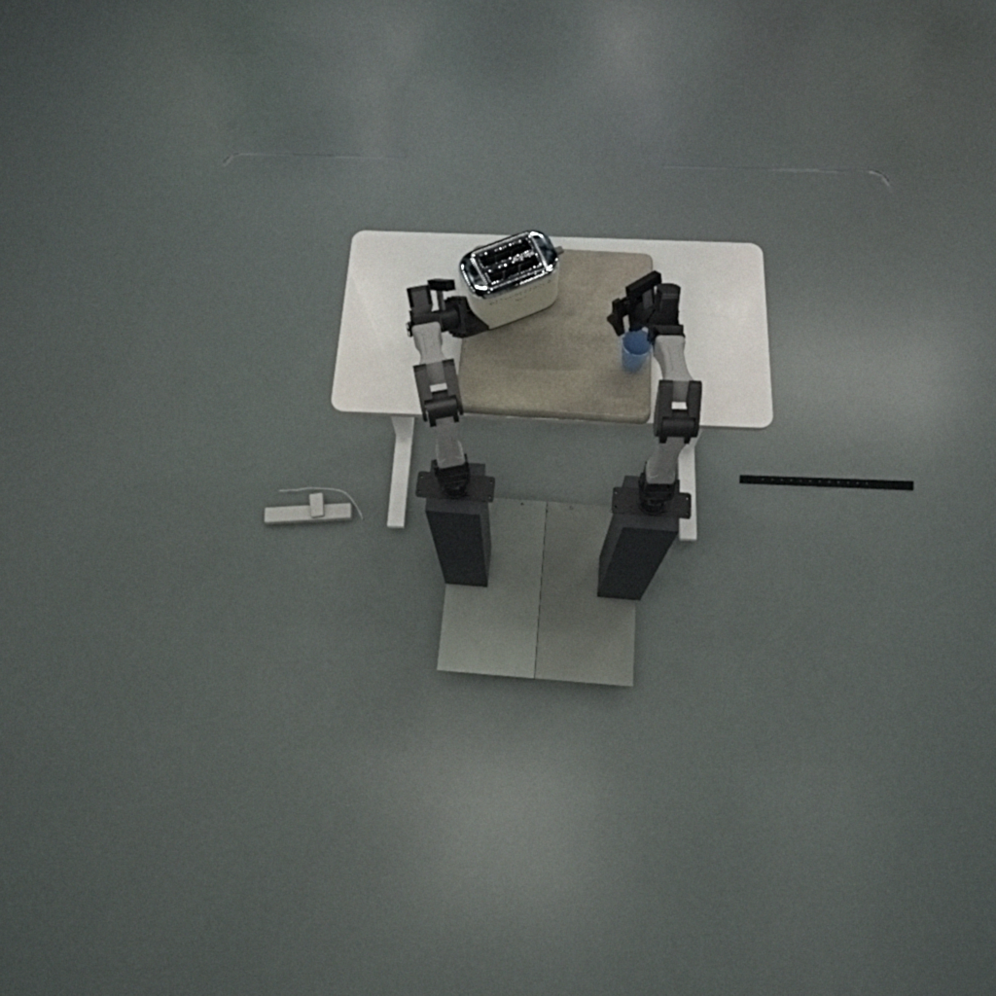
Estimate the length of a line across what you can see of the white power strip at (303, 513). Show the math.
Actual size ≈ 30.1 cm
Endpoints: (264, 516), (351, 511)
Size in pixels = √((351 - 264)² + (516 - 511)²) = 87 px
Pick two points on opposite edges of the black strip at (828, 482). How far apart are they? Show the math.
Actual size ≈ 60.3 cm
Endpoints: (739, 479), (914, 485)
Size in pixels = √((914 - 739)² + (485 - 479)²) = 175 px
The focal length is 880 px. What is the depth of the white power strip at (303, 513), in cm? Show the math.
Distance = focal length · actual size / size in pixels = 880 · 30.1 / 87 = 304.5 cm
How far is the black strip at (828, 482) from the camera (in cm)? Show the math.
Distance = focal length · actual size / size in pixels = 880 · 60.3 / 175 = 303.2 cm
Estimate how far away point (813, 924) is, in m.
2.611
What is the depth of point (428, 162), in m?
3.606
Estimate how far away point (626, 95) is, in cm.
371.2
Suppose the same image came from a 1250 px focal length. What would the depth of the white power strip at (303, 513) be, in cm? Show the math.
Distance = focal length · actual size / size in pixels = 1250 · 30.1 / 87 = 432.5 cm
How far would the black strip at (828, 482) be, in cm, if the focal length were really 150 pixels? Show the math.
Distance = focal length · actual size / size in pixels = 150 · 60.3 / 175 = 51.7 cm
